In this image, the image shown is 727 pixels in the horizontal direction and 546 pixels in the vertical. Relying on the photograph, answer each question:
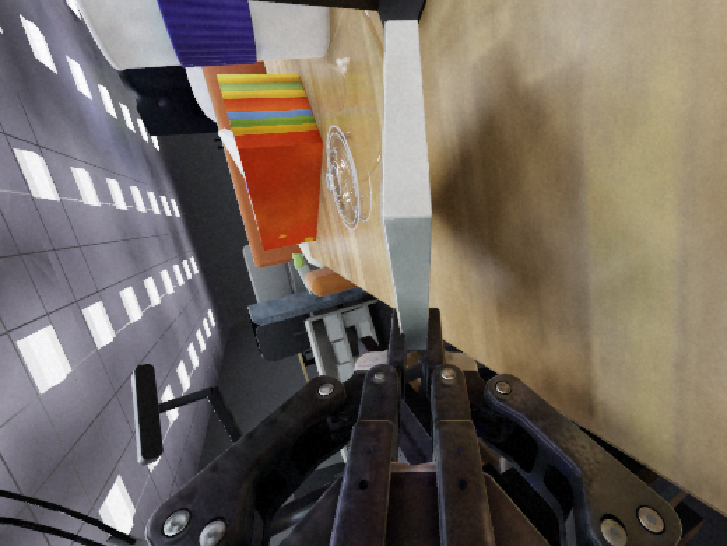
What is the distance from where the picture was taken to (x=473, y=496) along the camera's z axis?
0.076m

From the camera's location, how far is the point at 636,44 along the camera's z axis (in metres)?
0.074

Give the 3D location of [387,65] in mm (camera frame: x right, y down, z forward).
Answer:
(9, -63, 103)

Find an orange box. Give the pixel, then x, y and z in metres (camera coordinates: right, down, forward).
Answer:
[281,143], at (-0.084, -0.148, 0.409)

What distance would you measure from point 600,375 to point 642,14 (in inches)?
4.24

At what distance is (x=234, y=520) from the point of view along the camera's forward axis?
87 mm

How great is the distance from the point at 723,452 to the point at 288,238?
1.980 ft

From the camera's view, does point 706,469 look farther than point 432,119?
No

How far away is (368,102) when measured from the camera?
0.251 m

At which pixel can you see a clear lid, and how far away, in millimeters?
[347, 179], 300 millimeters

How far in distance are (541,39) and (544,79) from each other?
0.038ft

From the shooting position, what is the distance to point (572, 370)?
118 mm

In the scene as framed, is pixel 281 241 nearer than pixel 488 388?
No

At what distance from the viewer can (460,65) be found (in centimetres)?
14.3

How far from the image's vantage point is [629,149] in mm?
81

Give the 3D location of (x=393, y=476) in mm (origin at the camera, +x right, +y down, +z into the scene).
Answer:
(10, 56, 90)

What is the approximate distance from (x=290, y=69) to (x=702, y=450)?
57.1 cm

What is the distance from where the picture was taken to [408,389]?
0.390 meters

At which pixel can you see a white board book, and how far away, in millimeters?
(401, 251), 85 millimeters

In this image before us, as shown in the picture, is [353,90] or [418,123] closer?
[418,123]
